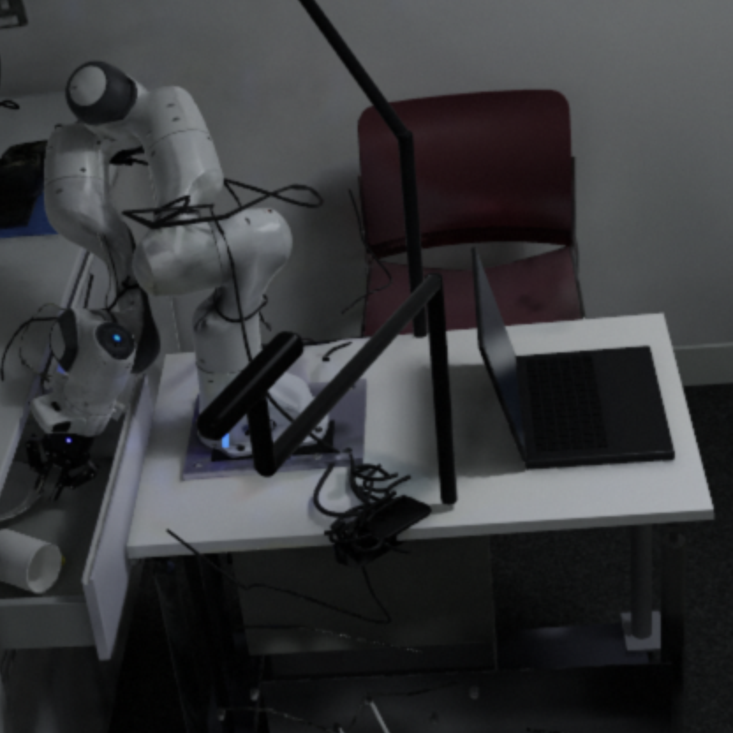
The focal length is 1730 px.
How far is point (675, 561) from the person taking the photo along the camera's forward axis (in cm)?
274.7

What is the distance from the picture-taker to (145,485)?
2833mm

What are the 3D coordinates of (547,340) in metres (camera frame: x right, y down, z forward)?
(0.316, -0.043, 3.110)

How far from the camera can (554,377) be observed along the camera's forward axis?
9.725 ft

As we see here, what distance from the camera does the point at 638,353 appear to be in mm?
3009

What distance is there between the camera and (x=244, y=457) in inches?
112.12

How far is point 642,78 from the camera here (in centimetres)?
401.8

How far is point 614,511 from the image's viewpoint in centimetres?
265.7

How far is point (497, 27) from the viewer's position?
3.96m

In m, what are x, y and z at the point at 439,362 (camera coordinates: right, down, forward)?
(0.106, -0.005, 2.565)

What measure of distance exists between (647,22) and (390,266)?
77.3 centimetres

